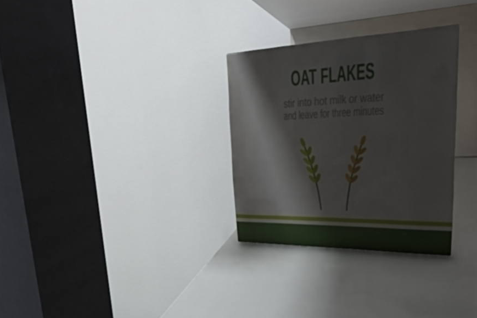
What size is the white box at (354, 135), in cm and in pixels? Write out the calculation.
Physical span ~ 13.5 cm
Edges: (230, 131), (455, 139)
Apparent span = sqrt((455 - 230)**2 + (139 - 131)**2) = 225 px
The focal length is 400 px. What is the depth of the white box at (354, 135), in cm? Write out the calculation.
Depth = focal length * physical span / apparent span = 400 * 13.5 / 225 = 24.0 cm
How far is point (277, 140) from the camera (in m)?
0.266
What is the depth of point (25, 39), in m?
0.191
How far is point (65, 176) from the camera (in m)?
0.215
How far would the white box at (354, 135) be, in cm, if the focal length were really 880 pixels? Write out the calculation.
Depth = focal length * physical span / apparent span = 880 * 13.5 / 225 = 52.8 cm
